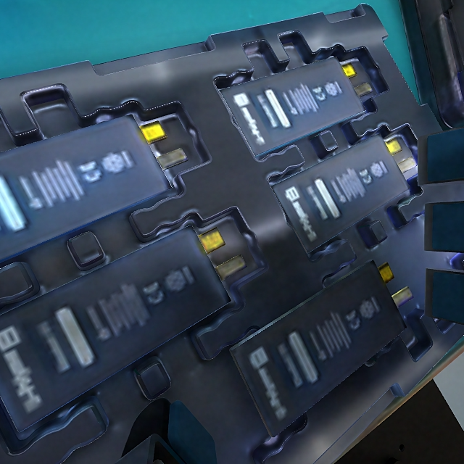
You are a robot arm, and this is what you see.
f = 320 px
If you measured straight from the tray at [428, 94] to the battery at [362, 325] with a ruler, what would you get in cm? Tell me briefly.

The distance separating the tray at [428, 94] and the battery at [362, 325] is roughly 20.7 centimeters.

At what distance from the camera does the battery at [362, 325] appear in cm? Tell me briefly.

The distance between the lens and the battery at [362, 325] is 17.2 centimeters.

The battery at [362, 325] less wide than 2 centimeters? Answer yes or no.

No.

